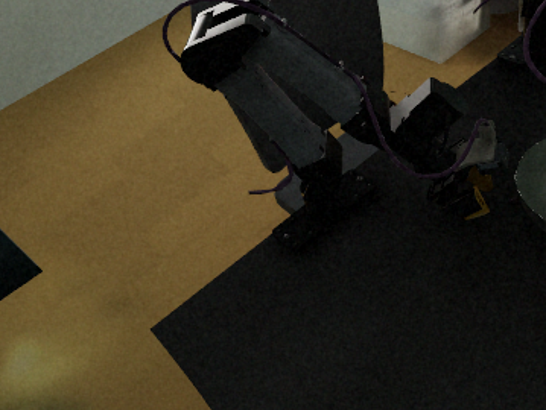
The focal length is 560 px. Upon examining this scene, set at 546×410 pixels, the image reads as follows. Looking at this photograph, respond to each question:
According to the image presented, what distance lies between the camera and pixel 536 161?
34.46 inches

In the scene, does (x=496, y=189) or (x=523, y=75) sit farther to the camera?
(x=523, y=75)

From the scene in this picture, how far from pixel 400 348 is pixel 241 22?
49.7 cm

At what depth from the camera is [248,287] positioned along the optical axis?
947 mm

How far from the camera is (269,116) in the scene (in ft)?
2.715

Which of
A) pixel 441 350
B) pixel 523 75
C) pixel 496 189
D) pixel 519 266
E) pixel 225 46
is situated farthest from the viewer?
pixel 523 75

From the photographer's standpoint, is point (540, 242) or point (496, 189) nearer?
point (540, 242)

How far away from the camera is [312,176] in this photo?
88.6cm

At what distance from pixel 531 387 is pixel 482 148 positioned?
1.119 ft

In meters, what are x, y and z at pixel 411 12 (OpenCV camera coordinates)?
(0.615, -0.854, 2.455)

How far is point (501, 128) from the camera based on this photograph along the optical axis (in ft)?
3.401

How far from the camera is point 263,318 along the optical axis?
89.7 cm

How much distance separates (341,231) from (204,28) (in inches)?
16.31

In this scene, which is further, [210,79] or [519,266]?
[519,266]

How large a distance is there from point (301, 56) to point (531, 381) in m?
0.525

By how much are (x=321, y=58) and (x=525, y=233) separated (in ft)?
1.399

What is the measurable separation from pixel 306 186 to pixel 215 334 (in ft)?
0.929

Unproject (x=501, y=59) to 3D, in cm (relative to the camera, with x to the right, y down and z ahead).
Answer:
(48.0, -30.6, 114.9)

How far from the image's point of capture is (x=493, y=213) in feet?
2.982

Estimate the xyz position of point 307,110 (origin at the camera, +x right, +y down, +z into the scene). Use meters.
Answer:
(0.090, -0.243, 1.434)

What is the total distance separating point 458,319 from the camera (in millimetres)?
799

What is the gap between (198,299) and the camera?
0.959 metres

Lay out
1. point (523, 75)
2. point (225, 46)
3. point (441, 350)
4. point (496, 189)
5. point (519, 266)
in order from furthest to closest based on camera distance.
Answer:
1. point (523, 75)
2. point (496, 189)
3. point (519, 266)
4. point (441, 350)
5. point (225, 46)
